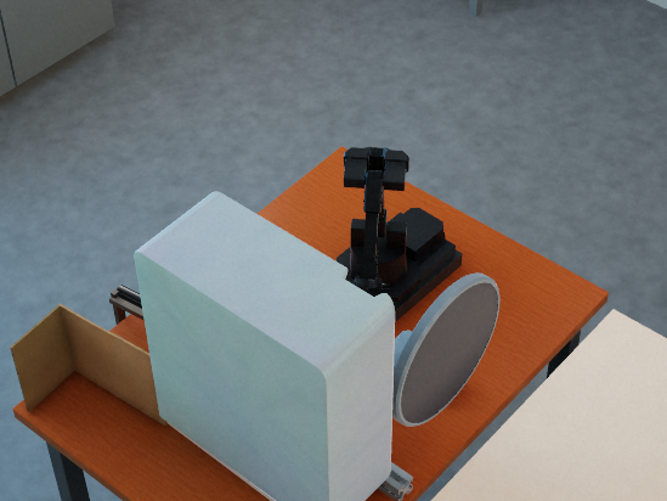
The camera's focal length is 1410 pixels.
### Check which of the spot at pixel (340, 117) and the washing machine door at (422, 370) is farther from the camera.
the spot at pixel (340, 117)

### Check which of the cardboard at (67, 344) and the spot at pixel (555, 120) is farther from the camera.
the spot at pixel (555, 120)

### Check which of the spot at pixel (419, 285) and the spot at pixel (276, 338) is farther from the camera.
the spot at pixel (419, 285)

